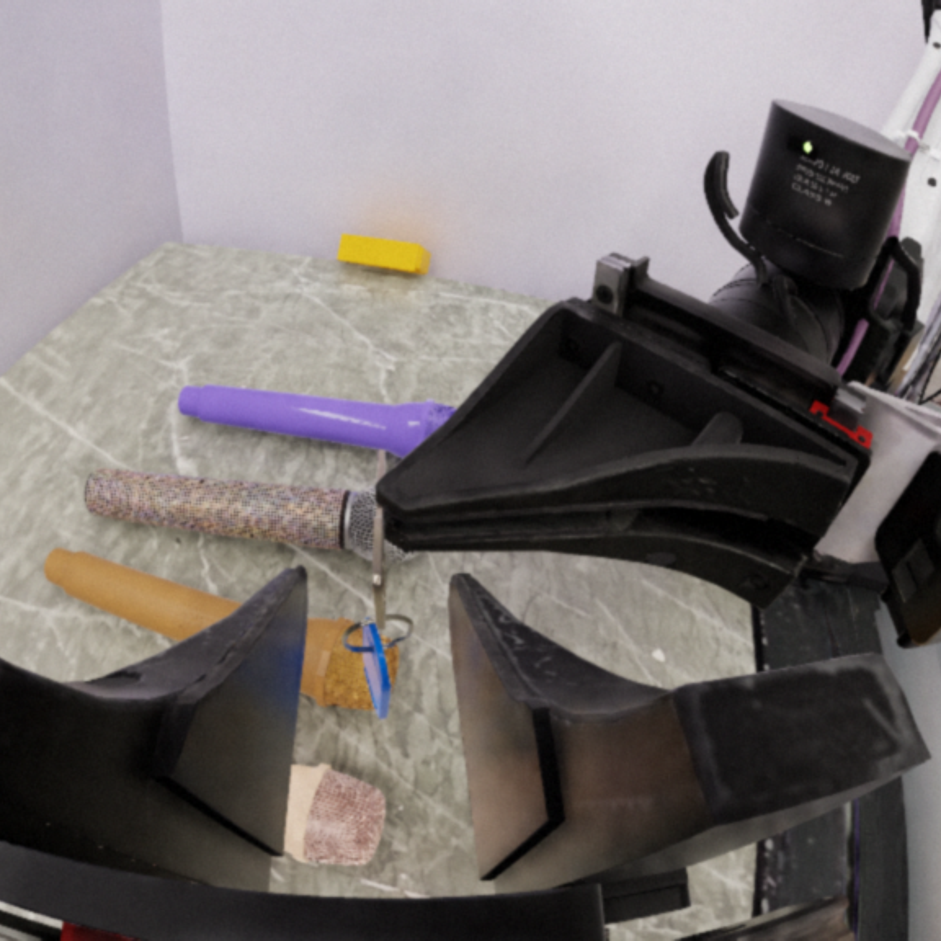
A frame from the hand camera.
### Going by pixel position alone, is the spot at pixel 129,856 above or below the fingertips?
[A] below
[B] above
A

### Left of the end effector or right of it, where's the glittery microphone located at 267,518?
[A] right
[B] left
B

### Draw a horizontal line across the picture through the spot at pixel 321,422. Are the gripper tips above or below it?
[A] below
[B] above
A

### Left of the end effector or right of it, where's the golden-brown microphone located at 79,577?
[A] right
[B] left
B

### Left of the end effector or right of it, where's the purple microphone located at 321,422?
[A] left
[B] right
A

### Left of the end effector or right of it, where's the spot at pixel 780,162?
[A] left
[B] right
B

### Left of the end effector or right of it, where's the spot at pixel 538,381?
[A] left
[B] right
B

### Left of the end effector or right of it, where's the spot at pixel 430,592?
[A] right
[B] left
A

